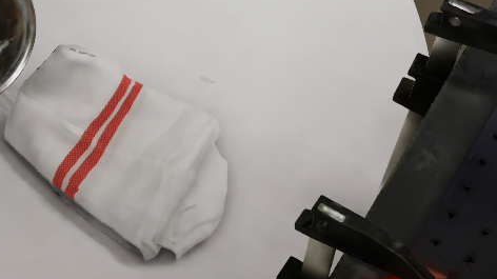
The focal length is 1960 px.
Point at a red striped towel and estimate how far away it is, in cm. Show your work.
Pixel: (154, 188)
Opposite edges: (19, 89), (222, 214)
Apparent span = √((222 - 19)² + (214 - 89)²) = 238 px
Actual span ≈ 20.5 cm
Depth = focal length × actual span / apparent span = 1960 × 20.5 / 238 = 168.8 cm
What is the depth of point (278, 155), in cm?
172.6
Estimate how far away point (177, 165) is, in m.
1.669
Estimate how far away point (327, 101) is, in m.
1.766
